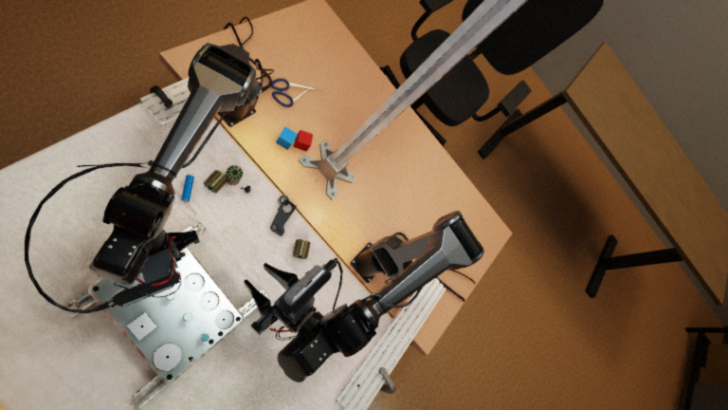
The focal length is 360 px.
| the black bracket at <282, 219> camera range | 96.7 cm |
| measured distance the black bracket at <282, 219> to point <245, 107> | 31.0 cm |
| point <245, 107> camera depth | 95.9 cm |
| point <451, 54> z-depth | 61.6 cm |
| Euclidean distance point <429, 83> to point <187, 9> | 172.4 cm |
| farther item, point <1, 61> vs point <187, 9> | point <187, 9> |
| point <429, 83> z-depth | 66.2 cm |
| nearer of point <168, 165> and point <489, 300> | point <168, 165> |
